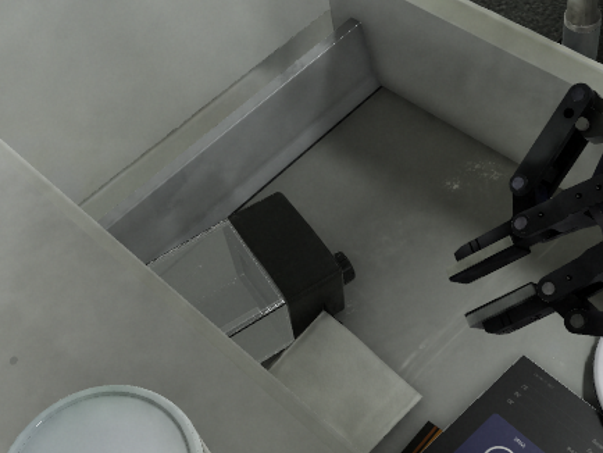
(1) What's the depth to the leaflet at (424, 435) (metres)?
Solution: 0.655
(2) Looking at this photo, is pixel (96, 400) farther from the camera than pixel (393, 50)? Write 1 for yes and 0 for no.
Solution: 0
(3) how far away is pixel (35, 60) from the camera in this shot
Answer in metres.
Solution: 1.400
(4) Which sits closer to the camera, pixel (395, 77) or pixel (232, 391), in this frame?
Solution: pixel (232, 391)
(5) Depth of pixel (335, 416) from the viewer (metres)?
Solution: 0.658
